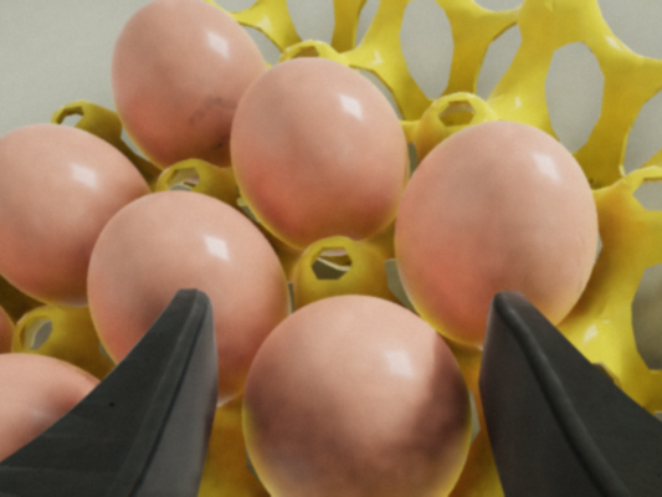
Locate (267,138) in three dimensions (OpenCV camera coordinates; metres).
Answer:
(-0.013, -0.023, 0.149)

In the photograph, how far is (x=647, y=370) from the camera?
0.161 metres

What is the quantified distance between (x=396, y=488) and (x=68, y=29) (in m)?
0.261

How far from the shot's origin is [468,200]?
128 millimetres

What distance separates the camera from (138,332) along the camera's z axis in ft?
0.447

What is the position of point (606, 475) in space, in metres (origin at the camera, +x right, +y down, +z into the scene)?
(0.030, 0.025, 0.077)

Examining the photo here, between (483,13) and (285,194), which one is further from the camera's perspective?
(483,13)

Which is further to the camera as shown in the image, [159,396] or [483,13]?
[483,13]

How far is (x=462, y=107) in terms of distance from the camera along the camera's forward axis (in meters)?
0.176

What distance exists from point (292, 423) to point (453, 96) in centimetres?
9.3

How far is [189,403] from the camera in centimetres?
10.4

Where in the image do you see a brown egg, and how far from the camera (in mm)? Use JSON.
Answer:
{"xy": [496, 174], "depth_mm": 127}

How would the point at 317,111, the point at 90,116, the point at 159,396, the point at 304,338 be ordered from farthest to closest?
the point at 90,116 > the point at 317,111 > the point at 304,338 > the point at 159,396

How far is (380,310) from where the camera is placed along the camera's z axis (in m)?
0.120

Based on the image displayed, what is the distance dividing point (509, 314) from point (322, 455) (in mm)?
37

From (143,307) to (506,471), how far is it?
7.1cm

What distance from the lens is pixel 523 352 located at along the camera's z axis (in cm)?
10.4

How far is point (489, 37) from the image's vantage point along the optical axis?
0.203 metres
